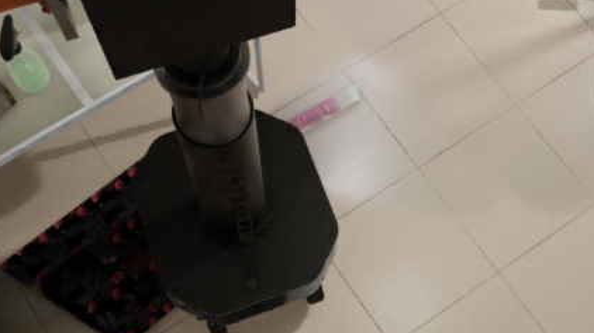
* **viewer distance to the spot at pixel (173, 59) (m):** 1.26
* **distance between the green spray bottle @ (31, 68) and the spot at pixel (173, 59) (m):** 0.78
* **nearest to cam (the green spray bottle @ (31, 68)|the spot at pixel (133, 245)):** green spray bottle @ (31, 68)
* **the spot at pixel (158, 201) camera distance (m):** 2.21
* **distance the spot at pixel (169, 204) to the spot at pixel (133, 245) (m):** 0.44
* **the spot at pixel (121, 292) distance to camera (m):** 2.54
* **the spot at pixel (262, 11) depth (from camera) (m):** 1.23
